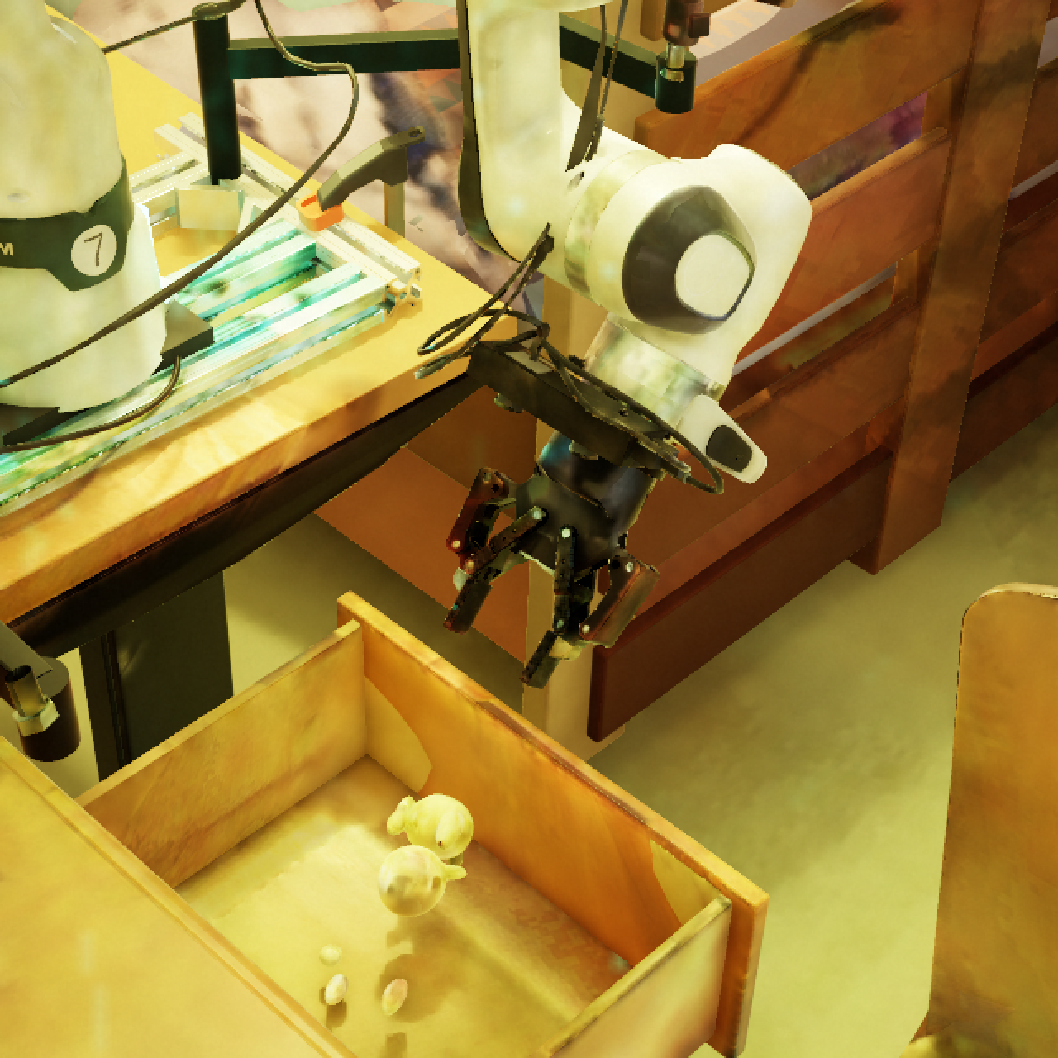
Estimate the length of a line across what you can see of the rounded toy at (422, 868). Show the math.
True size ≈ 7.8 cm
Endpoints: (414, 915), (436, 795)
Apparent size = √((436 - 414)² + (915 - 795)²) = 122 px
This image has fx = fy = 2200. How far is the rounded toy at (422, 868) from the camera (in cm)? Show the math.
Depth = focal length × true size / apparent size = 2200 × 7.8 / 122 = 140.7 cm
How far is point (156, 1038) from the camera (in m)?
1.104
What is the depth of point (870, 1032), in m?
2.051
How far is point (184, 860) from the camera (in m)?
1.391
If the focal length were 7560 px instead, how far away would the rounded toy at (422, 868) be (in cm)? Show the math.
Depth = focal length × true size / apparent size = 7560 × 7.8 / 122 = 483.3 cm
